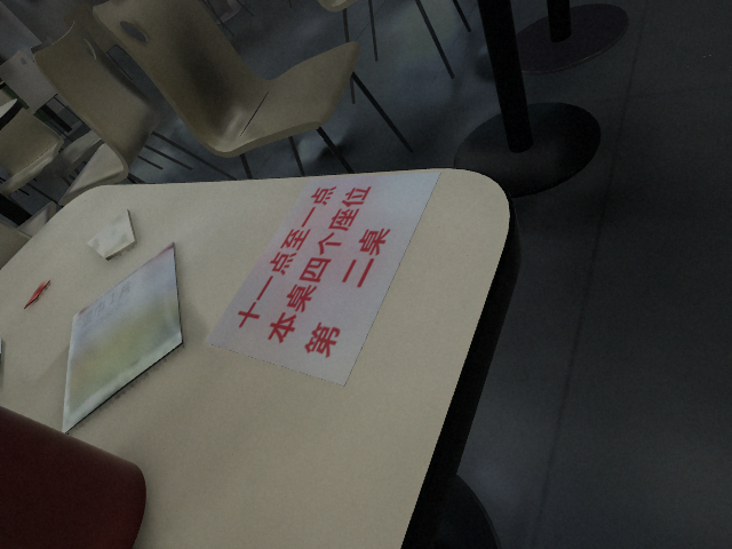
Is the white paper notice at column 328, row 318 nearer to the camera than the white napkin at column 125, row 235, or the other way round? Return JSON. Answer: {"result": "white paper notice"}
The chair at column 313, row 88 is further than the point at column 117, row 329 by how much, in m? Return JSON. Answer: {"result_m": 0.933}
Which one's nearer, the point at column 195, row 101 or the point at column 149, row 350? Return JSON. Answer: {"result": "point at column 149, row 350"}
Need depth of the point at column 53, row 498 from the camera. Give it in m. Return JSON. Answer: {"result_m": 0.154}
Is the flat rectangular packet at column 150, row 317 further away from the camera than the point at column 128, row 533? Return JSON. Answer: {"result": true}
What's the distance to the point at column 143, row 57 from the camera position, in m? Return JSON. Answer: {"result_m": 1.100}
